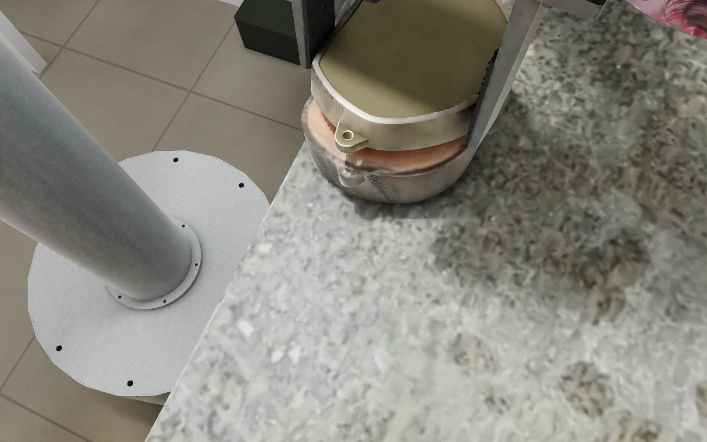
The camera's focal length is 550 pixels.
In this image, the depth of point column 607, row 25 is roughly 35.0 cm.
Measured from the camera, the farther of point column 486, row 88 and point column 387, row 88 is point column 387, row 88.
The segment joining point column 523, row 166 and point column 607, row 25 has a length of 11.8 cm.
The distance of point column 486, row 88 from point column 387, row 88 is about 5.3 cm.
